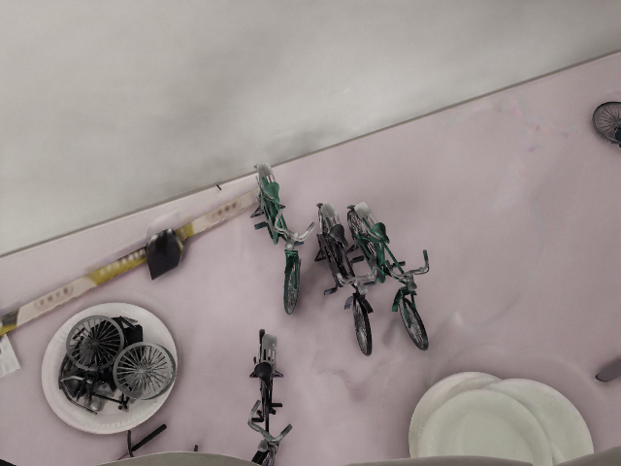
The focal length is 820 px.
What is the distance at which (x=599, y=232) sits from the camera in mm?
999

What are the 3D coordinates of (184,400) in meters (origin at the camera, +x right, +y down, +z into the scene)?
(-0.139, 0.185, 0.901)

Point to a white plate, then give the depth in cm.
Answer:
[113, 416], 88.8 cm

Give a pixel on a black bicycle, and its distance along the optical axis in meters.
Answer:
(334, 232), 0.888 meters

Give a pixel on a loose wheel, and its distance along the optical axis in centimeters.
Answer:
[93, 343], 90.7 centimeters

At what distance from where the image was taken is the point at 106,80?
0.762m

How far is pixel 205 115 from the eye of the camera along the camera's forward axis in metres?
0.875

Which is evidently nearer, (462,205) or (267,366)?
(267,366)

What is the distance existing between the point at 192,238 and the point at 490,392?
1.274 feet

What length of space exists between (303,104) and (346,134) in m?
0.118

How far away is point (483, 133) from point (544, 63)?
0.126 m

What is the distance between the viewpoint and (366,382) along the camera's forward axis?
91.5 centimetres

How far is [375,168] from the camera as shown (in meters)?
1.029

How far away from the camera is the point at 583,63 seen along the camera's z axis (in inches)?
43.54

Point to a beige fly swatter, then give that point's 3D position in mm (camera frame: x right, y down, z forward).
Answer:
(126, 260), at (-217, 33, 963)

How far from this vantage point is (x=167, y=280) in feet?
3.148

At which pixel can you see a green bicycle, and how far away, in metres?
(360,212), 0.914 metres

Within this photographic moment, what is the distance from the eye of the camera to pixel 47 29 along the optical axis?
0.677 metres

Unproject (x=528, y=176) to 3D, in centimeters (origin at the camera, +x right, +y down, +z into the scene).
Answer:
(27.5, -7.2, 103.0)

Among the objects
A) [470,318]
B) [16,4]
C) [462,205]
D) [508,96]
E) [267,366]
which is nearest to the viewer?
[16,4]

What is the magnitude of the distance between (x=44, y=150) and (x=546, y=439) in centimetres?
60.5
